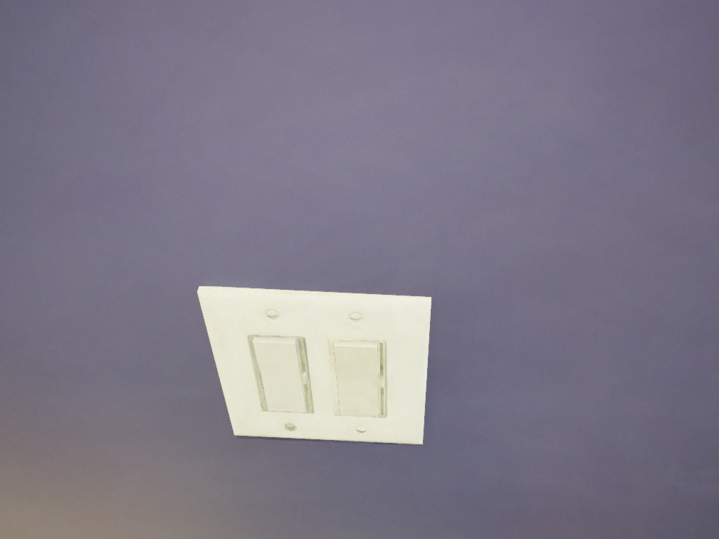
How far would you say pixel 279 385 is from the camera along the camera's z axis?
347 millimetres

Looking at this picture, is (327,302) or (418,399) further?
(418,399)

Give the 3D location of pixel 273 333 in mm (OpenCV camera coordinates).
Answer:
(-48, 36, 322)

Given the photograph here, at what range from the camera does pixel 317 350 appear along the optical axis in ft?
1.074

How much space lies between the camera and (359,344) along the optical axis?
318 mm

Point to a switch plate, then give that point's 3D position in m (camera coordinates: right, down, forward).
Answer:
[288, 313], at (-0.039, 0.024, 0.312)

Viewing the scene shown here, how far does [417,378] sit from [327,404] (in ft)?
0.200

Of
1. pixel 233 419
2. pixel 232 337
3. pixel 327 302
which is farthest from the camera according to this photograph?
pixel 233 419

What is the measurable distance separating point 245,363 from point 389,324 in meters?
0.092

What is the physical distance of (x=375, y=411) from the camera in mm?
354

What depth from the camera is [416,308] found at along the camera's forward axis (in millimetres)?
303

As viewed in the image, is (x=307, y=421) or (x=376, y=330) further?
(x=307, y=421)

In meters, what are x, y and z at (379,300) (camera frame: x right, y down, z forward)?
(0.010, 0.017, 0.302)

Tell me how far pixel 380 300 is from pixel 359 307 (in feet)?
0.041

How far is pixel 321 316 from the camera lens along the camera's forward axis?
12.25 inches

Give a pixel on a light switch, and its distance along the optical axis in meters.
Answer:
[359, 396], 0.347 meters

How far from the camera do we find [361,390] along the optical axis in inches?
13.51

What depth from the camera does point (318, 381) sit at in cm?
34.3

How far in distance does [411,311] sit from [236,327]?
0.325 ft
